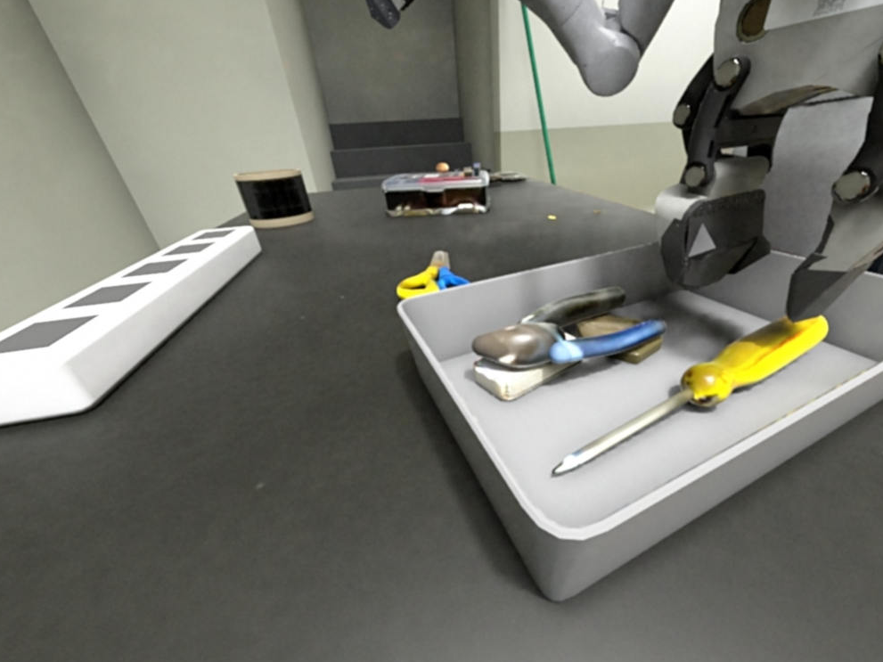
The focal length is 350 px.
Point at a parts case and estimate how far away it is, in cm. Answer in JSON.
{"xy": [412, 193], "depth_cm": 52.0}
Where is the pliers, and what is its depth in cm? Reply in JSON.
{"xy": [534, 345], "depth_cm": 14.6}
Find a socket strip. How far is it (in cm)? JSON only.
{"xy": [72, 366], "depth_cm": 16.1}
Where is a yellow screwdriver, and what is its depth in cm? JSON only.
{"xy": [748, 355], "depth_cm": 14.6}
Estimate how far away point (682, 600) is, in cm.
9.0
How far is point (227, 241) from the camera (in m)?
0.329
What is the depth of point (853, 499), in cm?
11.2
